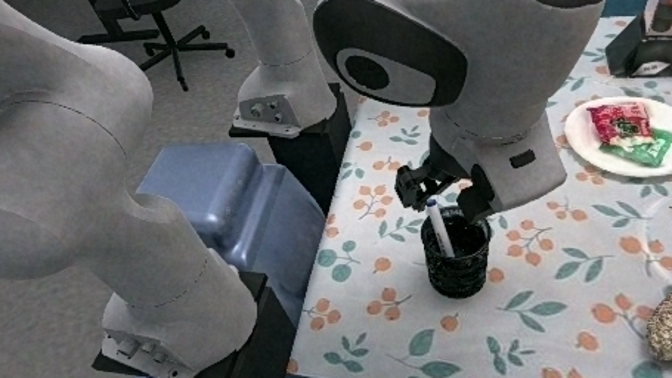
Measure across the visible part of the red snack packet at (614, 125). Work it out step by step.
True size ≈ 8.9 cm
Edges: (595, 127), (649, 122)
Size in pixels = √((649 − 595)² + (127 − 122)²) = 54 px
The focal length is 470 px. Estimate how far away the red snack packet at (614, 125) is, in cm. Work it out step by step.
Distance from the camera = focal length × true size ÷ size in pixels = 470 × 8.9 ÷ 54 = 77.5 cm
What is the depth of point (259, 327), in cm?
67.6
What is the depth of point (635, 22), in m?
0.923
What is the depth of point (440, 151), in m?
0.423
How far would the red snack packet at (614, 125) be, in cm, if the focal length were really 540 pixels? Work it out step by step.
Distance from the camera = focal length × true size ÷ size in pixels = 540 × 8.9 ÷ 54 = 89.0 cm
